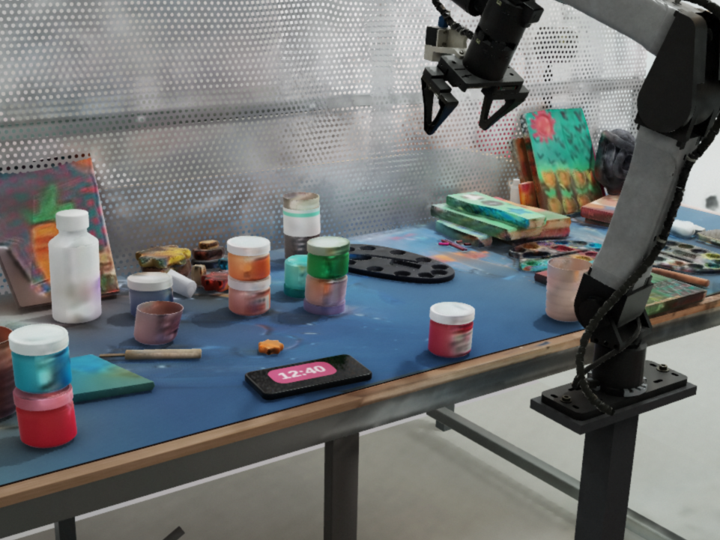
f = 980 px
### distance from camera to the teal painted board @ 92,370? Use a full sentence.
The distance between the lens and the teal painted board @ 92,370 is 1.24 m.

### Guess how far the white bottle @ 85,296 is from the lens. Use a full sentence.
The depth of the white bottle @ 85,296 is 1.41 m.

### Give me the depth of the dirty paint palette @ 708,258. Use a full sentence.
The camera sees the dirty paint palette @ 708,258 at a depth of 1.76 m.

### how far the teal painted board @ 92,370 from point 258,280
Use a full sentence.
The actual distance between the teal painted board @ 92,370 and point 258,280 is close to 0.31 m.

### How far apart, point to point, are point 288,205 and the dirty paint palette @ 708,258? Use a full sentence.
The real-world distance between point 288,205 and the dirty paint palette @ 708,258 is approximately 0.76 m.

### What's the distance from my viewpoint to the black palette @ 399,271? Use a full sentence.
The black palette @ 399,271 is at a depth of 1.65 m.

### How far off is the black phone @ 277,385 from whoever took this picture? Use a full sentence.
The distance from the camera to the black phone @ 277,385 is 1.21 m.

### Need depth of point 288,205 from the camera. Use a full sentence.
The camera sees point 288,205 at a depth of 1.68 m.

